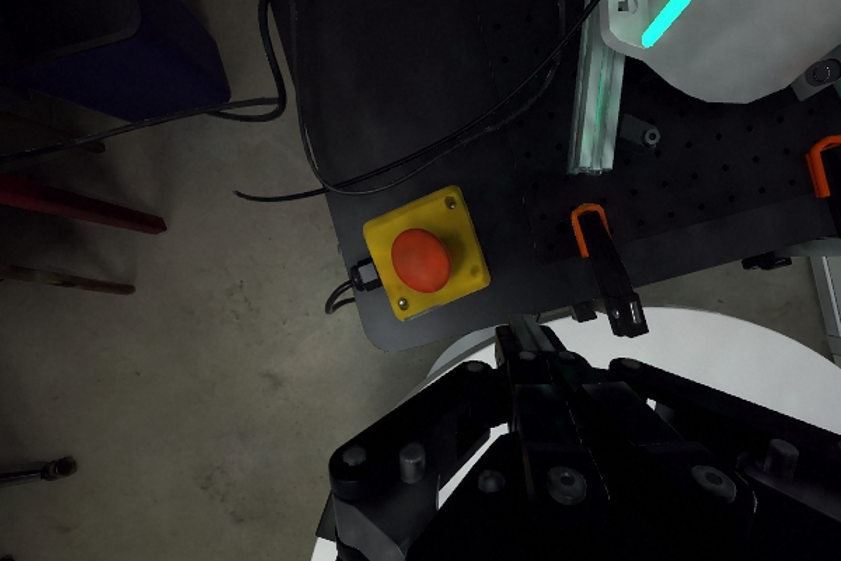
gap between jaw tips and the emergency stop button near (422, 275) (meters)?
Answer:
0.065 m.
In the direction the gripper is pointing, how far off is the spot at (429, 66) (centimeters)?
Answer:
18.1 cm.
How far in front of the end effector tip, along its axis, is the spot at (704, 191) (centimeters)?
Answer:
15.4 cm.
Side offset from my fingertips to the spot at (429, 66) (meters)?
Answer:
Left 0.044 m.
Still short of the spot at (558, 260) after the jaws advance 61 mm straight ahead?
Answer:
Yes.
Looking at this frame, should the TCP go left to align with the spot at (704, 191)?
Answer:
No.
